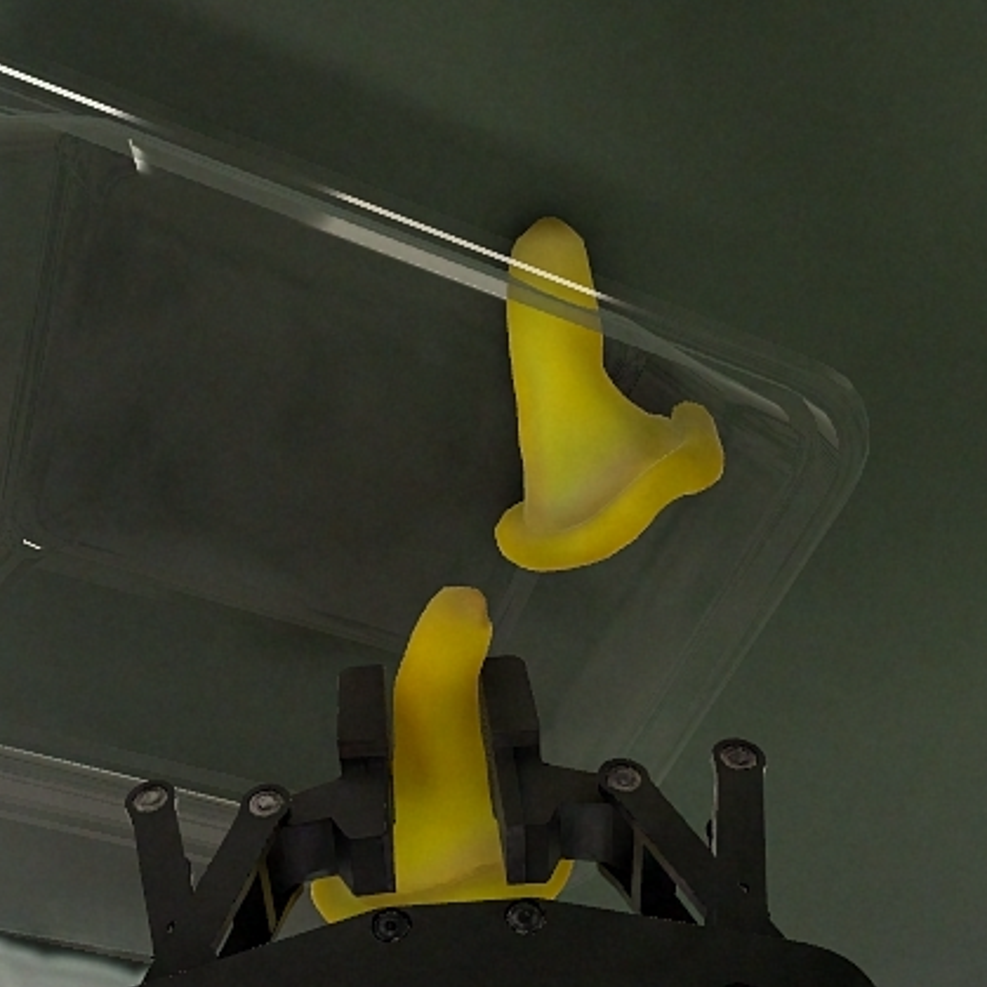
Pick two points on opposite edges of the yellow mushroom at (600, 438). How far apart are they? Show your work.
Actual size ≈ 3.6 cm
Edges: (518, 434), (716, 444)
Size in the image = √((716 − 518)² + (444 − 434)²) = 198 px
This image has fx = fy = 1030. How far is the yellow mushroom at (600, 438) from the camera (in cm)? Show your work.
Distance = focal length × actual size ÷ size in the image = 1030 × 3.6 ÷ 198 = 18.7 cm
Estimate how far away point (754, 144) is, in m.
0.178
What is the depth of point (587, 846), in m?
0.151
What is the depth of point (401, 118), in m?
0.173
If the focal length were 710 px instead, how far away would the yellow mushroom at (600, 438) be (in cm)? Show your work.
Distance = focal length × actual size ÷ size in the image = 710 × 3.6 ÷ 198 = 12.9 cm
